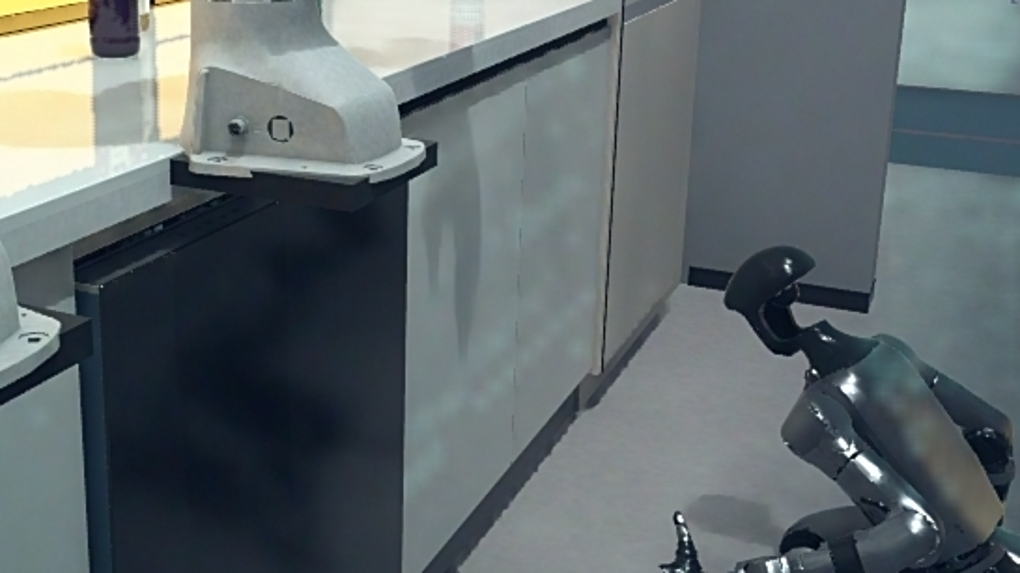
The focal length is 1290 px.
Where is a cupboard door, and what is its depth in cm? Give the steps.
Position in the image: (557, 359)
Edge pixels: (555, 410), (567, 43)
Span in the image = sqrt((567 - 555)**2 + (410 - 43)**2) = 367 px
Actual span ~ 66.5 cm
Depth = focal length * actual span / span in the image = 1290 * 66.5 / 367 = 233.7 cm
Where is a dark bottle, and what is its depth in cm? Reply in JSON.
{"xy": [109, 34], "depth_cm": 154.8}
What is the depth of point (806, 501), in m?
2.223
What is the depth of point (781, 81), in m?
3.072
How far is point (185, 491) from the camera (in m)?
1.186
